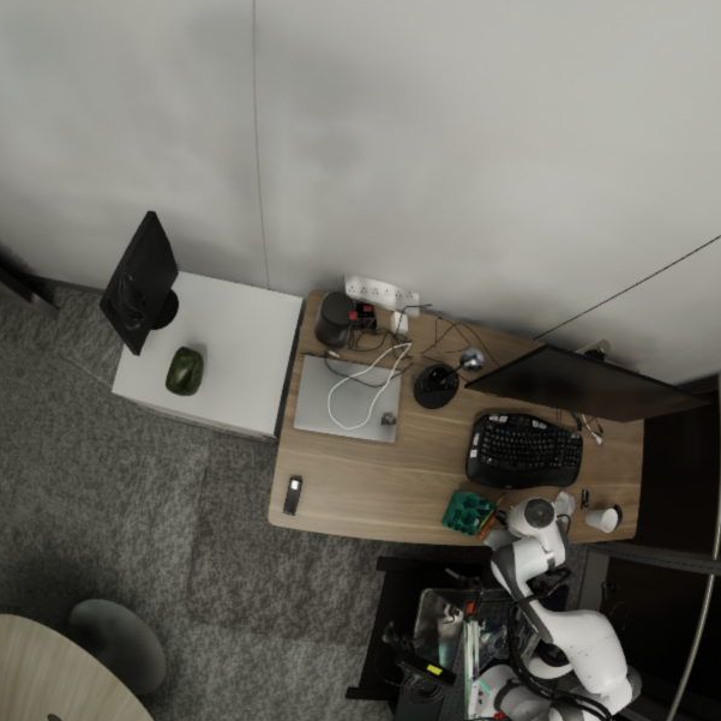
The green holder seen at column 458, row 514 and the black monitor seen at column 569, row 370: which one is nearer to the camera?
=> The black monitor
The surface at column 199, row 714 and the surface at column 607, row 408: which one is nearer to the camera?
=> The surface at column 607, row 408
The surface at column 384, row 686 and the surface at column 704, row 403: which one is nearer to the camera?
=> The surface at column 704, row 403
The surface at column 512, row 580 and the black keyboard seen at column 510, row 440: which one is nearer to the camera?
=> The surface at column 512, row 580
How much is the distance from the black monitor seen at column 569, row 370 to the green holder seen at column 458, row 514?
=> 55.5 cm
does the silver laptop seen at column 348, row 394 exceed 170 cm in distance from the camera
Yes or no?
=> No
